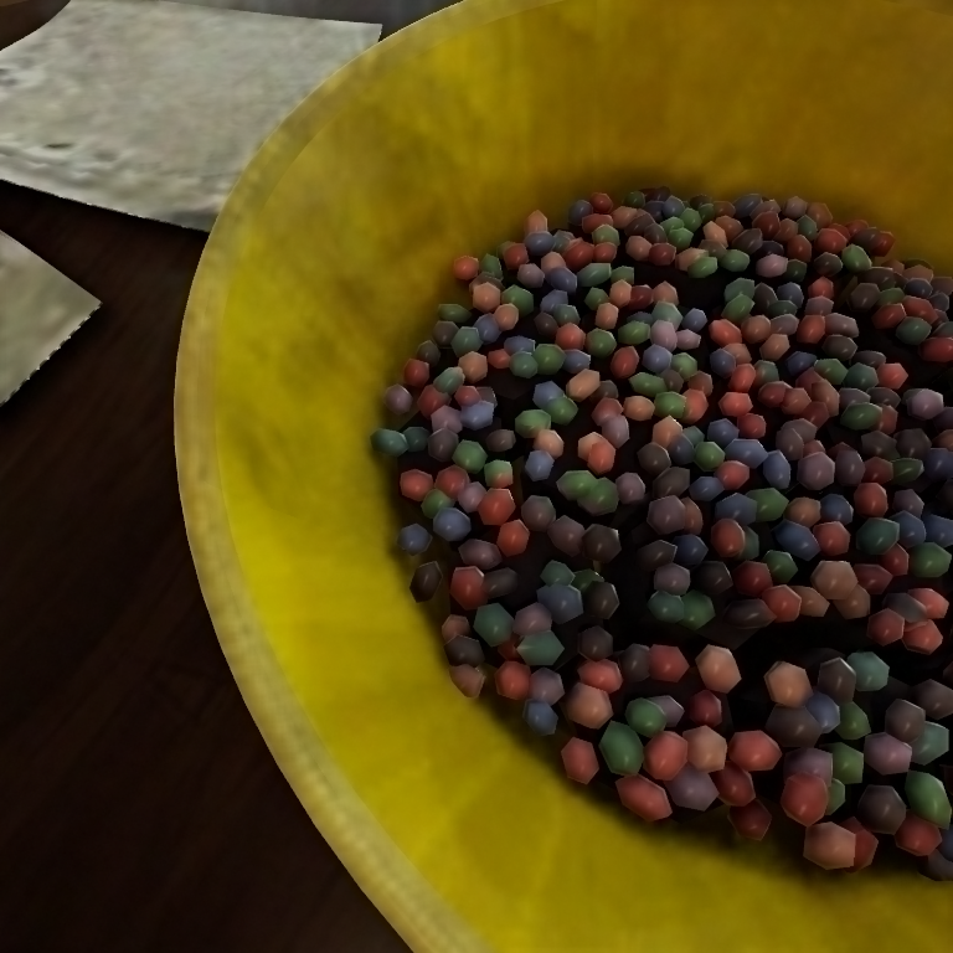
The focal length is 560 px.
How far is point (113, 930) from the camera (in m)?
0.093
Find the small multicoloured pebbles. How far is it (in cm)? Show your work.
Pixel: (521, 596)
Endpoints: (522, 699), (541, 496)
Span in pixels = sqrt((541 - 522)**2 + (699 - 496)**2) = 204 px
True span ~ 3.1 cm
Distance = focal length * true span / span in pixels = 560 * 3.1 / 204 = 8.5 cm
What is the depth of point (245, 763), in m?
0.104
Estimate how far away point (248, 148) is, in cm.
17.9
